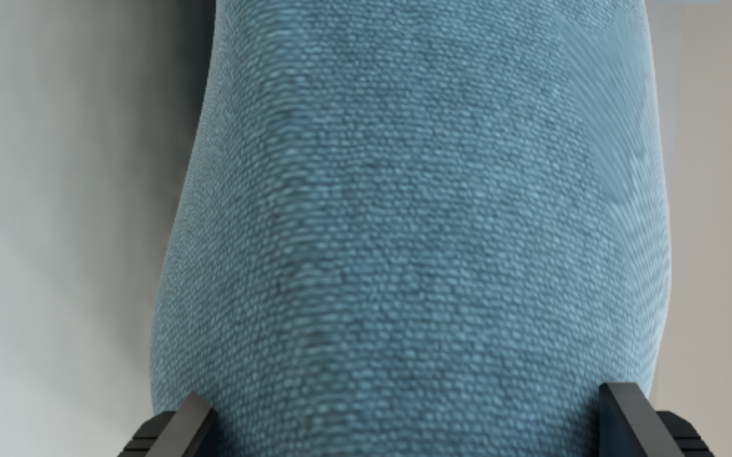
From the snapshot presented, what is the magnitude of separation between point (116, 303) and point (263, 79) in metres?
0.17

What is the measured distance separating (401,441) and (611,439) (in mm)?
38

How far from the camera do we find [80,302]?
0.930ft

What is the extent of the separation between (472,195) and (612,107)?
5.0cm

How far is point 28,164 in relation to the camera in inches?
10.28

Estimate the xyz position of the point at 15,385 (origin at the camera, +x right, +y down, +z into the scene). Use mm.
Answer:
(-107, 48, 277)

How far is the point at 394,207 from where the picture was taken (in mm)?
133

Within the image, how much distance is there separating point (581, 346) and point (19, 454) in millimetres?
208

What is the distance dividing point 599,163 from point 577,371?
0.141ft

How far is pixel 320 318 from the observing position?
0.404 ft

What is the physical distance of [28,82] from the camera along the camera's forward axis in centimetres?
25.5

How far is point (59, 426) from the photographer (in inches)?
11.38

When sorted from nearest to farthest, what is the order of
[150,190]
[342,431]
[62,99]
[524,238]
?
1. [342,431]
2. [524,238]
3. [62,99]
4. [150,190]

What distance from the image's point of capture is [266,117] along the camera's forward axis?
0.14 meters

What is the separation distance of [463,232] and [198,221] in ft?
0.17

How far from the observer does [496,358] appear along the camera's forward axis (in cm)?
12.8

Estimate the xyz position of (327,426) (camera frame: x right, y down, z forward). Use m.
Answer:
(-0.005, 0.026, 0.116)

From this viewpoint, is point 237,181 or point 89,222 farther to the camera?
point 89,222

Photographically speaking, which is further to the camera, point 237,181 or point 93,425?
point 93,425

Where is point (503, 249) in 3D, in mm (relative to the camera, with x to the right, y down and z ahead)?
(22, 3, 137)

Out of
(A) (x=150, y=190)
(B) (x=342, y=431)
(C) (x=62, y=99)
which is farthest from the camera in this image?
(A) (x=150, y=190)

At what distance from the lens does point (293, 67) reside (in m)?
0.14
